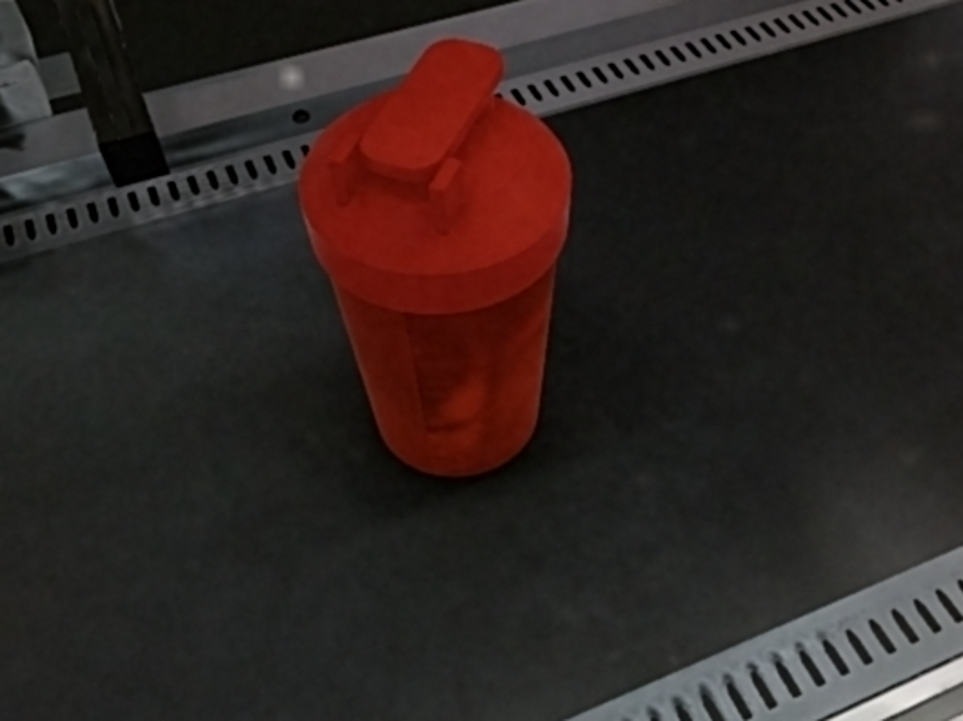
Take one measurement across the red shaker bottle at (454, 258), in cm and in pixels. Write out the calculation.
True span ≈ 8.7 cm
Edges: (338, 301), (568, 217)
Span in pixels = √((568 - 338)² + (301 - 217)²) = 245 px
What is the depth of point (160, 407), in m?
0.45
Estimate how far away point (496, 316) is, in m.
0.33
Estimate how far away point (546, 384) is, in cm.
45.7
